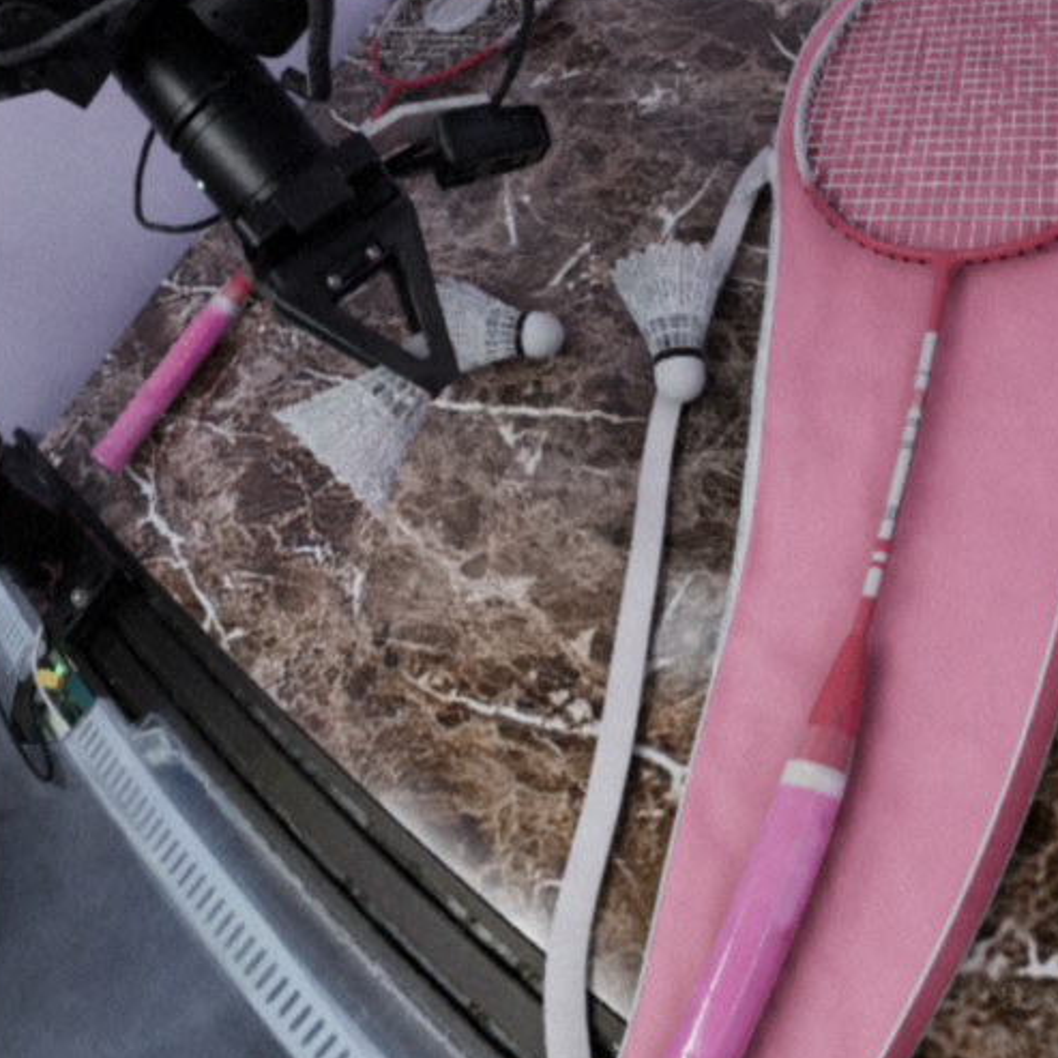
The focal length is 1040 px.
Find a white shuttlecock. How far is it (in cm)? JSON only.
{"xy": [385, 473], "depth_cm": 42.9}
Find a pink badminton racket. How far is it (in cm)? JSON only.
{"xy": [784, 829], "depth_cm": 33.0}
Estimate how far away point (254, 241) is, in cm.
39.9
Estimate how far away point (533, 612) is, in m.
0.52
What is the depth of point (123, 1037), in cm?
49.6
